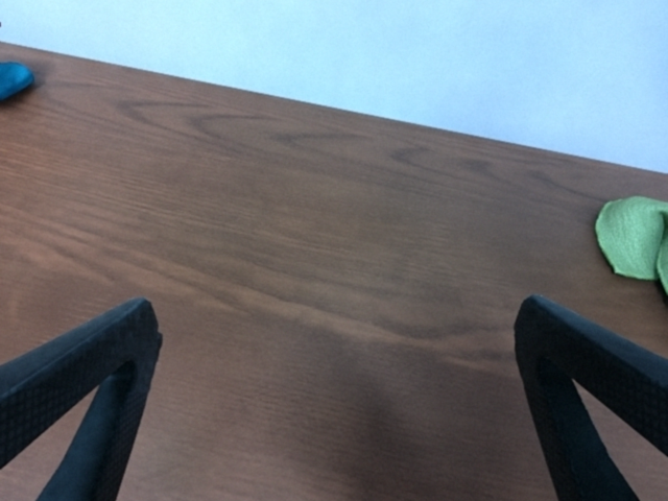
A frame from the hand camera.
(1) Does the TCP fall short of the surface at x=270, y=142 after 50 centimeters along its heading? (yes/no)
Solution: no
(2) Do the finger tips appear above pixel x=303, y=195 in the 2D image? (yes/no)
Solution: no
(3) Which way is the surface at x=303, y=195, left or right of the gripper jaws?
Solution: left
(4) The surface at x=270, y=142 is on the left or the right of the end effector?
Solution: left
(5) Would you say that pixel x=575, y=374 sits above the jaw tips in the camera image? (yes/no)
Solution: no
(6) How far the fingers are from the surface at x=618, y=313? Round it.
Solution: approx. 33 centimeters
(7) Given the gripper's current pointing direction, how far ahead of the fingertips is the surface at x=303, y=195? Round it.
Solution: approx. 29 centimeters
